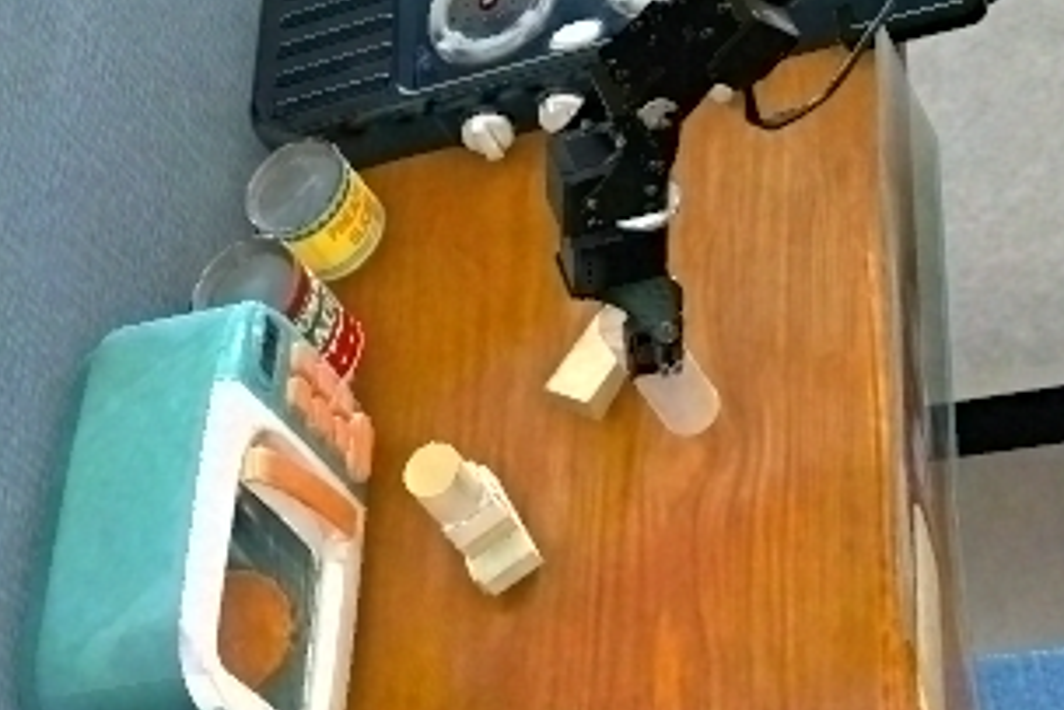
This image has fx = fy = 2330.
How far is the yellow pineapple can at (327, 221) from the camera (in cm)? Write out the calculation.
True span: about 8.7 cm
Opposite edges: (266, 159), (368, 262)
Span in the image = sqrt((368 - 266)^2 + (262 - 159)^2) = 145 px
Depth = focal length * true span / span in the image = 2330 * 8.7 / 145 = 139.8 cm
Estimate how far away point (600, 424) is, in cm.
123.4
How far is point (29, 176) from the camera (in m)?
1.218
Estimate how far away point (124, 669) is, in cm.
108.3
